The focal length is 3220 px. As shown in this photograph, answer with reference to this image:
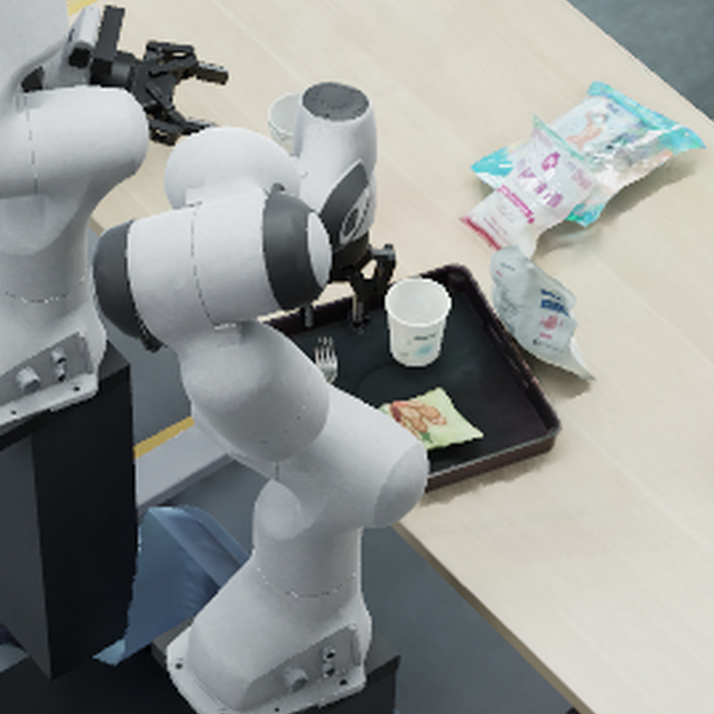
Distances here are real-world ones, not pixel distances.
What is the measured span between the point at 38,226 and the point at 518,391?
1.950 feet

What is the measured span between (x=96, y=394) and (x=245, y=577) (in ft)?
1.340

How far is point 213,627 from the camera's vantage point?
335.7 centimetres

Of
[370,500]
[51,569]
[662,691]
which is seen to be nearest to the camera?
[370,500]

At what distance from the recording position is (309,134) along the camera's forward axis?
10.747ft

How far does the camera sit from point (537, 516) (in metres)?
3.580

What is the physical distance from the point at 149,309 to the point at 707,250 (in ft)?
3.692

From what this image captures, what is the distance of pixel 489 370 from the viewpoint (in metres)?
3.707

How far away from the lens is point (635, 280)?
12.501 ft

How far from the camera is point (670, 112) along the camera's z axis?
399.0 cm

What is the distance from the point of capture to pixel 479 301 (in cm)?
374.9

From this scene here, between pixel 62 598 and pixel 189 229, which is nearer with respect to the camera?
pixel 189 229

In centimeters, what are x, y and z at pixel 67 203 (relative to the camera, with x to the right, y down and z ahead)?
(-31.0, -16.5, 344.9)

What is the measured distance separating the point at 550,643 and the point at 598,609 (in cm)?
7.1

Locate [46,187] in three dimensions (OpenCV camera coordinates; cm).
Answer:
(-33.0, -18.1, 342.1)

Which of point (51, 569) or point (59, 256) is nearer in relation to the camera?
point (59, 256)

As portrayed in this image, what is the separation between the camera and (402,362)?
371.0cm

